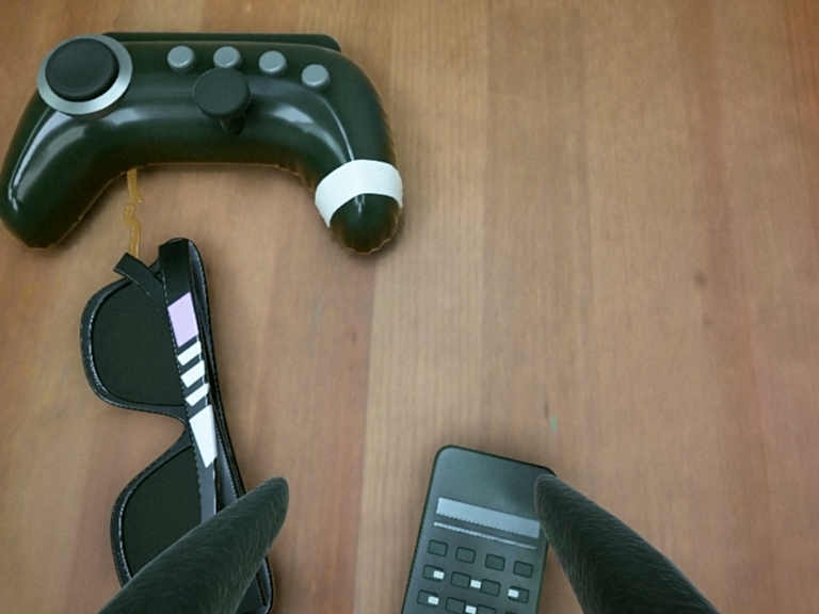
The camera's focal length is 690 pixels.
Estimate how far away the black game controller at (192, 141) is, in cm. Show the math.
Physical size ≈ 14.7 cm
Opposite edges: (11, 139), (394, 144)
Apparent size = √((394 − 11)² + (144 − 139)²) = 383 px
Distance = focal length × physical size / apparent size = 690 × 14.7 / 383 = 26.5 cm
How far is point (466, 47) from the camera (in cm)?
31.4
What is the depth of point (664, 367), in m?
0.268
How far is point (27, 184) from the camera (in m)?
0.261
